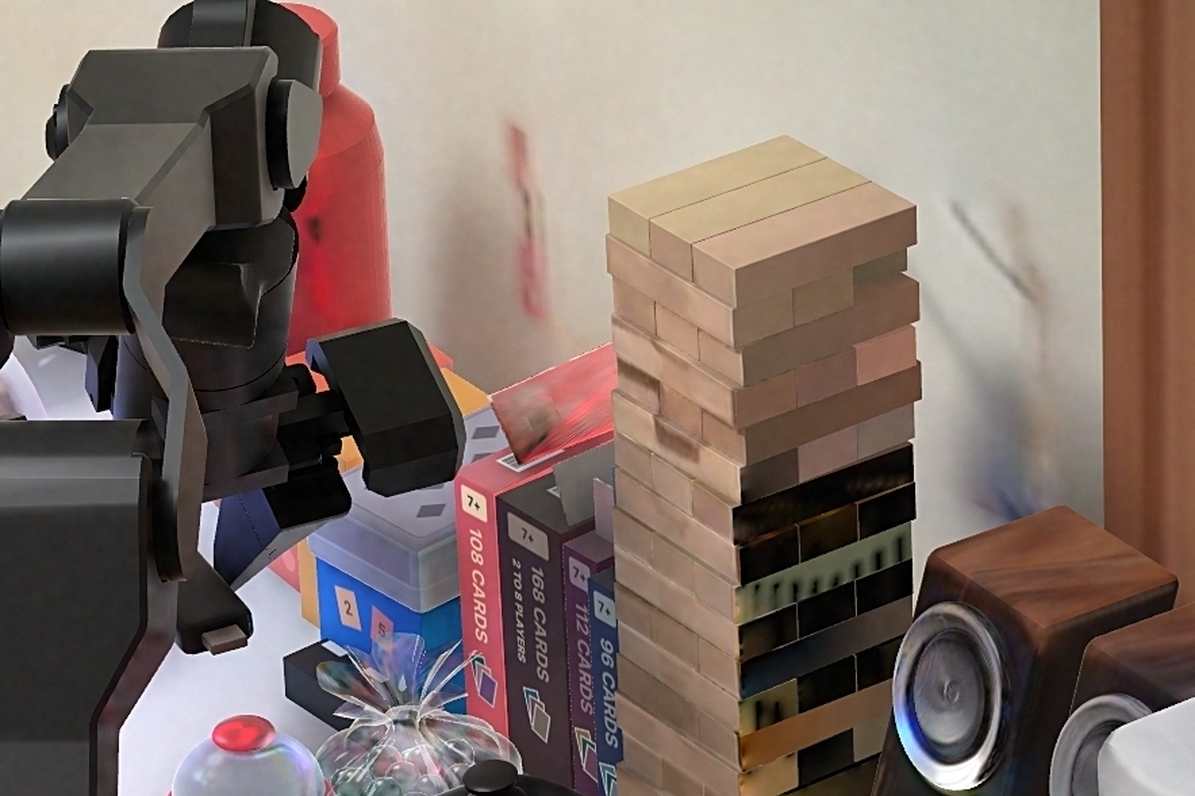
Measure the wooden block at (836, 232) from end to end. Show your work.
Real span ≈ 8.0 cm
Edges: (693, 283), (916, 205)
Apparent span = sqrt((916 - 693)^2 + (283 - 205)^2) = 236 px
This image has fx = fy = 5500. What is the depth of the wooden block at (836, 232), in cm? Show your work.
Distance = focal length * real span / apparent span = 5500 * 8.0 / 236 = 186.4 cm
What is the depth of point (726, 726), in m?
1.906
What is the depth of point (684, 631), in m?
1.911
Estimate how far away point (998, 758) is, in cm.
186.3
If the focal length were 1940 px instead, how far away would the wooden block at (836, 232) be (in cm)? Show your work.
Distance = focal length * real span / apparent span = 1940 * 8.0 / 236 = 65.8 cm
